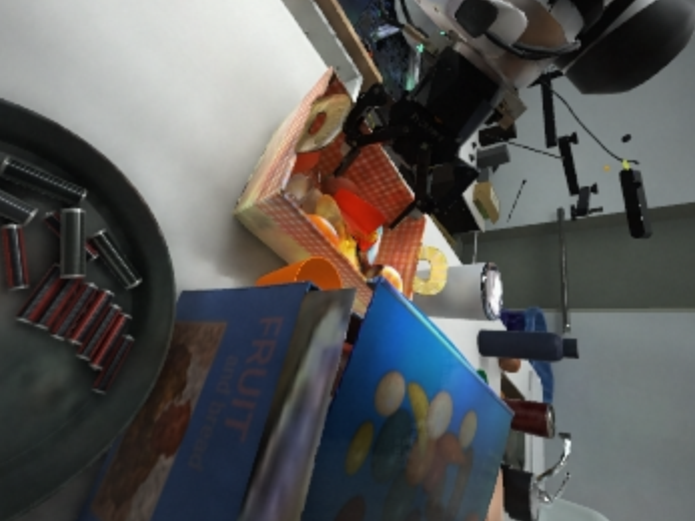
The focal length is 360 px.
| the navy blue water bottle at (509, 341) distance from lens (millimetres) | 958 |
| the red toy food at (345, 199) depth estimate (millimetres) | 431 |
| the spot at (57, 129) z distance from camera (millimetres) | 216 |
